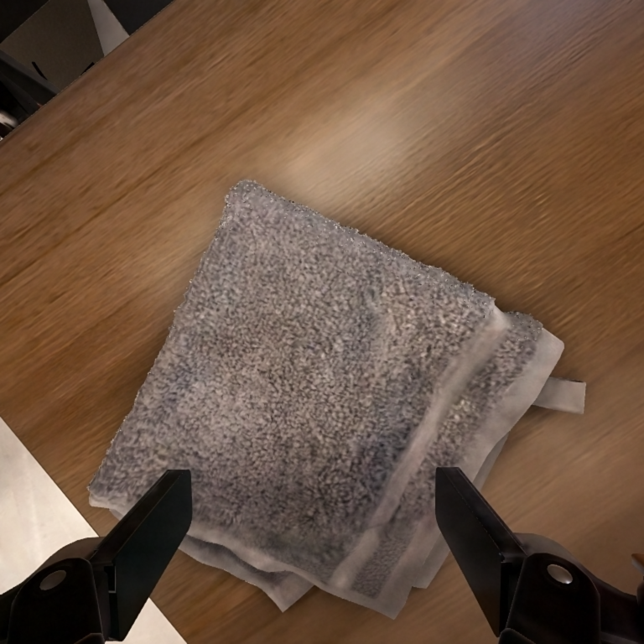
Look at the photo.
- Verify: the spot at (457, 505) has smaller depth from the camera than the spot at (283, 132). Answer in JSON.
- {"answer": true}
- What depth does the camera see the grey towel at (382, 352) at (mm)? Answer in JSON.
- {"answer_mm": 140}
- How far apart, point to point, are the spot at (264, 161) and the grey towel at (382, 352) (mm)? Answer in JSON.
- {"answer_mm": 117}
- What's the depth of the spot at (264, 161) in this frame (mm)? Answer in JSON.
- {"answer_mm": 155}
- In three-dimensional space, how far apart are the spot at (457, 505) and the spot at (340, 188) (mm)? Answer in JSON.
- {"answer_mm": 147}
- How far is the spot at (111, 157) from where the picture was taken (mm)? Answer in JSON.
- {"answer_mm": 155}
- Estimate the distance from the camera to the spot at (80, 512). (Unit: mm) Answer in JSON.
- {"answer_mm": 169}
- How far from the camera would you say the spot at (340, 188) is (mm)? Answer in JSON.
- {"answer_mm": 156}
